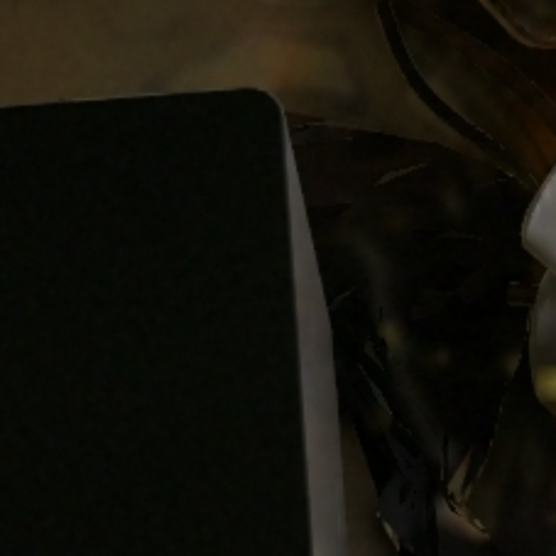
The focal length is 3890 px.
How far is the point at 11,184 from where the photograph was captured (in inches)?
25.85

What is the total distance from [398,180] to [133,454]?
24.9 centimetres

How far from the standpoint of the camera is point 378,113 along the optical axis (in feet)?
2.959

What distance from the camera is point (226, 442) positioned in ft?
2.124

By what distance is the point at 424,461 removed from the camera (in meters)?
0.875

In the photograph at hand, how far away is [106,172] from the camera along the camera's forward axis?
65.6 cm

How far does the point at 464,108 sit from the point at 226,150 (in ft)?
0.824

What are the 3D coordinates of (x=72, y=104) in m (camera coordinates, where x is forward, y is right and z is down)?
(0.659, -0.035, -0.029)

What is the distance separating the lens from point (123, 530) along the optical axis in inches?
25.42

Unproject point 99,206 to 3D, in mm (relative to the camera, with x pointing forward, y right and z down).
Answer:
(655, -30, -12)

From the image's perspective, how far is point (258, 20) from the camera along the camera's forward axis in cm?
90.7

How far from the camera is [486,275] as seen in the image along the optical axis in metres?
0.884

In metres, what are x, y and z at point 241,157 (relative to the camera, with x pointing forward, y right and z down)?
(0.656, -0.006, -0.020)

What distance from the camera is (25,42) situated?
90.9cm
